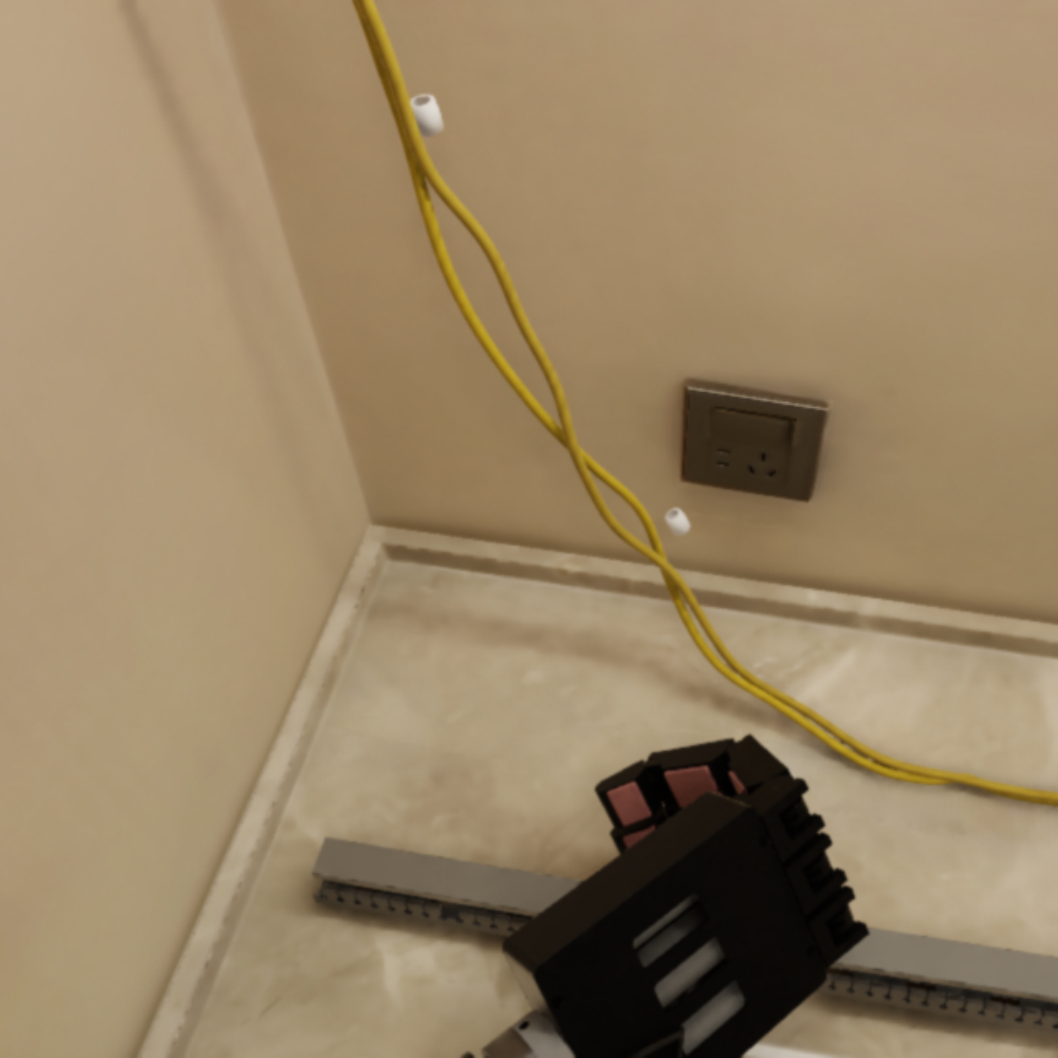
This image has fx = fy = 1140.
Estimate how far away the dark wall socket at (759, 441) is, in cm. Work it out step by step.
Actual size ≈ 9.1 cm
Opposite edges: (682, 429), (821, 451)
Apparent size = √((821 - 682)² + (451 - 429)²) = 141 px
Depth = focal length × actual size / apparent size = 1140 × 9.1 / 141 = 73.6 cm
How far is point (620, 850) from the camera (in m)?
0.67
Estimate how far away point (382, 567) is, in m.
0.88
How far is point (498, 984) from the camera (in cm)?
69.2
